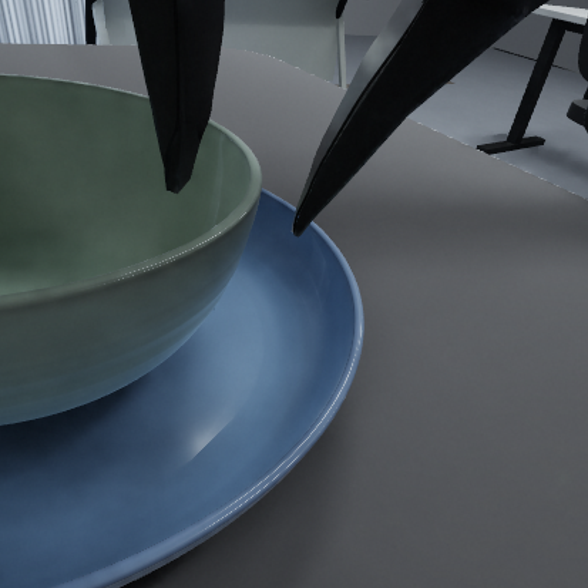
- depth to the surface at column 387, row 279: 8.8 inches
- depth to the surface at column 305, row 319: 6.9 inches
- depth to the surface at column 93, row 229: 7.4 inches
- depth to the surface at column 154, row 390: 5.7 inches
- depth to the surface at column 513, row 201: 12.6 inches
- depth to the surface at column 235, row 400: 5.8 inches
